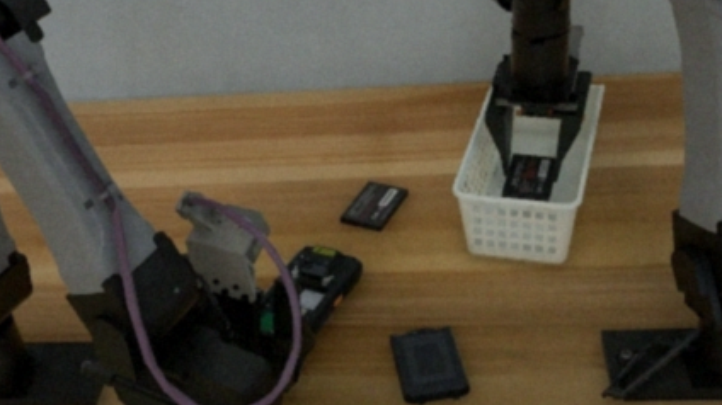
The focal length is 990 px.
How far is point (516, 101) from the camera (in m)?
1.000
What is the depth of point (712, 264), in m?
0.778
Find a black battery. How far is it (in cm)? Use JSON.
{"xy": [383, 198], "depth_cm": 110.2}
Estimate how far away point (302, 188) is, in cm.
114.9
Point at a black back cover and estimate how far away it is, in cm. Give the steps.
Pixel: (421, 358)
Edge pixels: (397, 373), (461, 358)
Size in pixels = sqrt((461 - 397)^2 + (373 - 358)^2) = 66 px
Physical size: about 5.9 cm
Depth = focal length * physical size / size in pixels = 990 * 5.9 / 66 = 88.5 cm
